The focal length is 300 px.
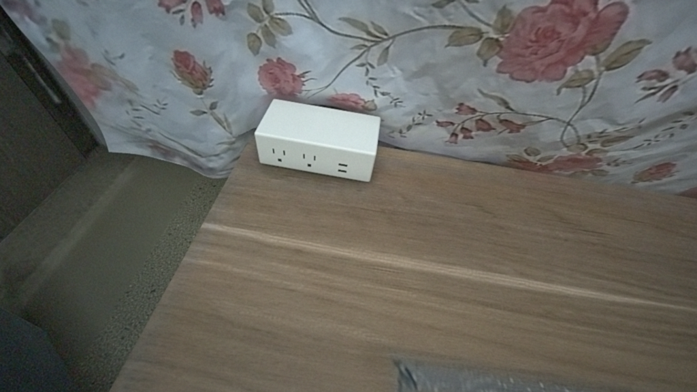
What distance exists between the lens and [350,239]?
1.026ft

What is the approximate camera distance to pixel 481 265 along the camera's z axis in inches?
12.16

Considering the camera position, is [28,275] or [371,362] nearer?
[371,362]

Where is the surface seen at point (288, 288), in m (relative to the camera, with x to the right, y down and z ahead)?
(-0.056, 0.085, 0.274)

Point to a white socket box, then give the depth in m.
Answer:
[295,136], 0.331 m

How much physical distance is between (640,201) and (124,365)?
0.59 metres

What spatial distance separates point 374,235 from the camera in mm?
319

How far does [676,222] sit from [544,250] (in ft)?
0.67

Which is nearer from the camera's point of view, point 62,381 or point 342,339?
point 342,339

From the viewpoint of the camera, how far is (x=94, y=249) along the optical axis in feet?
3.82

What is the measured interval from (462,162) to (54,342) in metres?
1.34

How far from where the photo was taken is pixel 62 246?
3.803ft

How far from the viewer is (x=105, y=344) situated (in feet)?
3.17

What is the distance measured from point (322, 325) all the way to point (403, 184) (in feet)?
0.63

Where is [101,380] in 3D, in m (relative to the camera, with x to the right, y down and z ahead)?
(-0.754, 0.564, 0.906)

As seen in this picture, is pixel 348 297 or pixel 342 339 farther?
pixel 348 297

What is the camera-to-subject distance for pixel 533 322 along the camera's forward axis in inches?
10.85

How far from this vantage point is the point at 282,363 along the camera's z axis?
235mm
